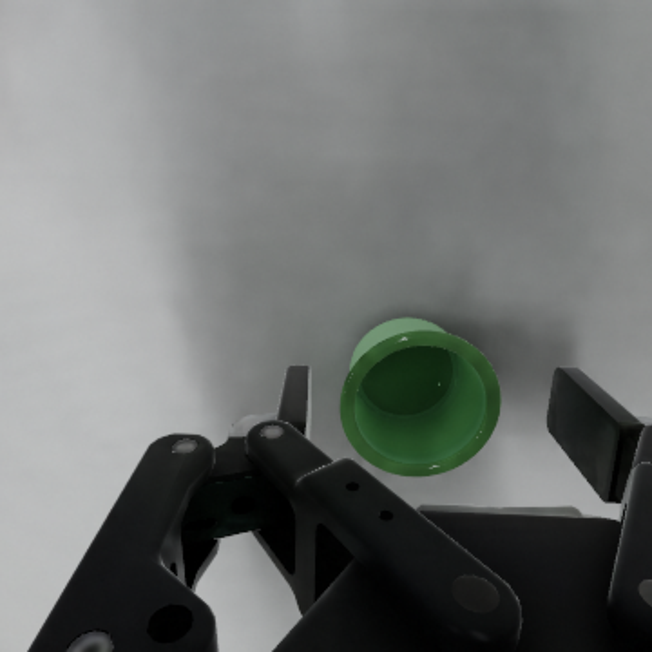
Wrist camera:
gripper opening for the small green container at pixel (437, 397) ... 55 millimetres.
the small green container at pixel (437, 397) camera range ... 211 millimetres.
